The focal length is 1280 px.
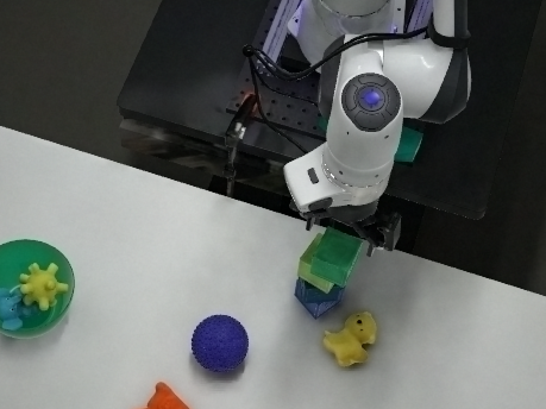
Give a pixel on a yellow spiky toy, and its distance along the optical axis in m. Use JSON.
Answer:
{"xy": [42, 284], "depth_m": 1.892}

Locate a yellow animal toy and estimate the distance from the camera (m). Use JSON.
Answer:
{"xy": [343, 343], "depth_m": 1.917}

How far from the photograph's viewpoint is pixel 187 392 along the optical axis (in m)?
1.900

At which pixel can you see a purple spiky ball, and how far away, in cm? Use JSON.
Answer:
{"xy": [218, 340], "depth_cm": 185.5}

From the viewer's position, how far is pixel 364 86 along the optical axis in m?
1.473

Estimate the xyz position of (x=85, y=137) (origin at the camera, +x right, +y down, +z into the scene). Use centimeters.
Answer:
(-43.7, -15.6, 297.8)

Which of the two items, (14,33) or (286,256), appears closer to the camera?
(286,256)

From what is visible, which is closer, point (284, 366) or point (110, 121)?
point (284, 366)

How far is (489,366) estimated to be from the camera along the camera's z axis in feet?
6.396

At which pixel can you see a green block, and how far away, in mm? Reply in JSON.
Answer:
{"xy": [332, 259], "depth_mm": 1781}

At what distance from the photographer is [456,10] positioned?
1.494 metres

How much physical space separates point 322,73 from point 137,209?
59.8cm

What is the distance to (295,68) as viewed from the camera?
2.049 m

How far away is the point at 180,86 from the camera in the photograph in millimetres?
2034

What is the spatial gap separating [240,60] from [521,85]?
1.247m

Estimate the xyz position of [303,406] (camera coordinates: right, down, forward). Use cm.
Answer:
(4.6, 30.0, 190.1)

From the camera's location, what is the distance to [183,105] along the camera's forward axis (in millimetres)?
2017

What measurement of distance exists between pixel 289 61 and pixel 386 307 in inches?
16.28

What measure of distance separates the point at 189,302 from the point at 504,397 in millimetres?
501

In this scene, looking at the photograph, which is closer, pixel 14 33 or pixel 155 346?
pixel 155 346

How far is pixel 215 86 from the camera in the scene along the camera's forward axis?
80.25 inches
